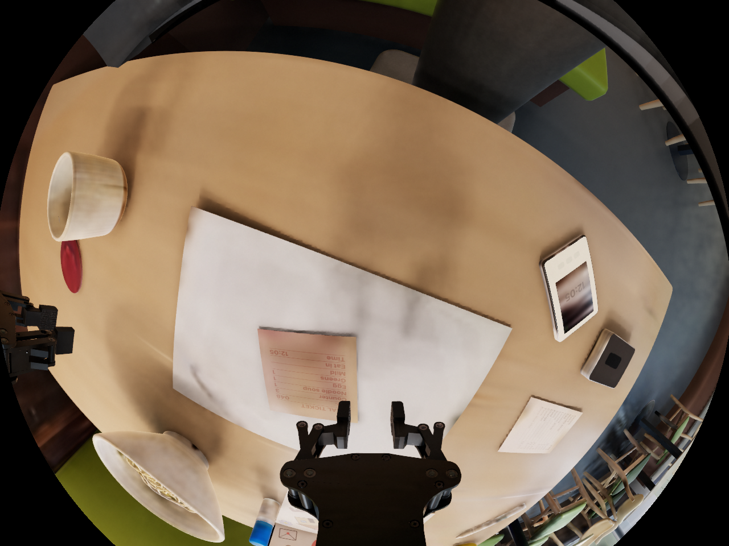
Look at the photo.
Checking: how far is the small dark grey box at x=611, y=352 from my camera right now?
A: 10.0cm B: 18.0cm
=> B: 18.0cm
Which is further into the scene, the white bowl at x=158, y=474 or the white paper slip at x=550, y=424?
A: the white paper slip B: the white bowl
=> A: the white paper slip
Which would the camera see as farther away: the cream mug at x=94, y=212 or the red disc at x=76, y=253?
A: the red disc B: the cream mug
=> A: the red disc
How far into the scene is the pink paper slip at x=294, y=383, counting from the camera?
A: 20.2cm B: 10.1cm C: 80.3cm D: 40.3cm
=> A: 20.2cm
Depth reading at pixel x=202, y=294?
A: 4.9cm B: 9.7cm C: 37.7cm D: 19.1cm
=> D: 19.1cm
